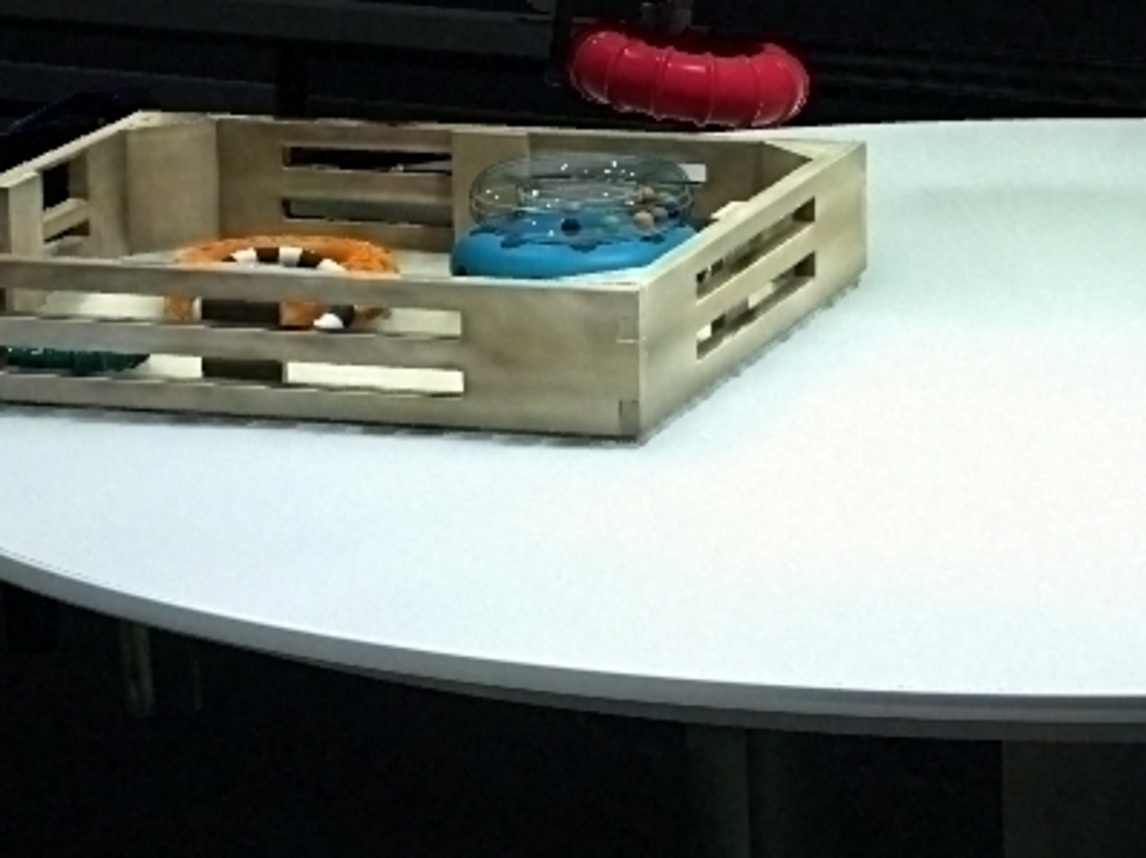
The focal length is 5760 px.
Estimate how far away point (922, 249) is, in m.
2.254
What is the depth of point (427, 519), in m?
1.850
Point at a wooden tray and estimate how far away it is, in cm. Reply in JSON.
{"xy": [479, 352], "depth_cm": 195.6}
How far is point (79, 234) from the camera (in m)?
2.232
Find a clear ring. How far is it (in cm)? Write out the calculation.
Position in the image: (634, 211)
Edges: (470, 198), (693, 198)
Size in the image = 693 − 470 = 223 px
True size ≈ 8.3 cm
Distance from the camera = focal length × true size / size in the image = 5760 × 8.3 / 223 = 214.4 cm
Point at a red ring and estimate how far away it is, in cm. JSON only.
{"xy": [727, 64], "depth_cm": 222.8}
